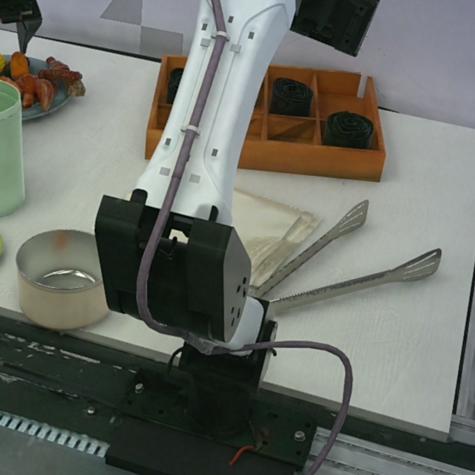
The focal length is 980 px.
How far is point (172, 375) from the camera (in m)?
1.10
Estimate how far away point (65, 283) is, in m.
1.19
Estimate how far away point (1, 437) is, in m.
0.99
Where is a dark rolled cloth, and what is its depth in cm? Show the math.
Pixel: (349, 125)
Opposite edges: (325, 127), (373, 131)
Apparent span = √((373 − 325)² + (131 − 127)²) = 48 px
True span ≈ 6.9 cm
Depth = focal length × true span / apparent span = 980 × 6.9 / 48 = 140.9 cm
